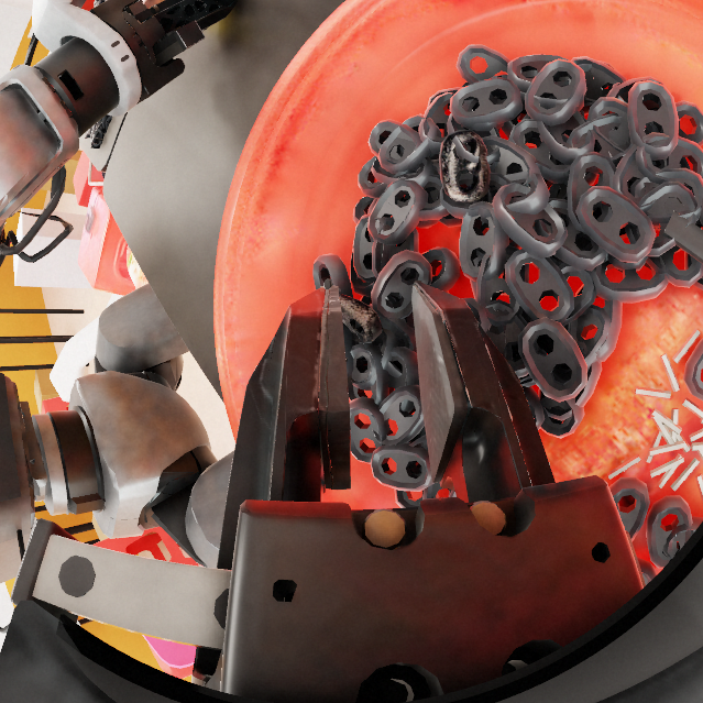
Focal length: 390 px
How far do the arm's fingertips sit from point 382,12? Give it in cm. Roughly is fine.
=> 10 centimeters.
Forward distance along the tool axis, fingertips to point 290,92? Give it in cm. Roughly is fine.
=> 6 centimeters.
Is the closest approach of the TCP's axis to point 290,92 within 3 centimeters? Return a boolean.
=> False
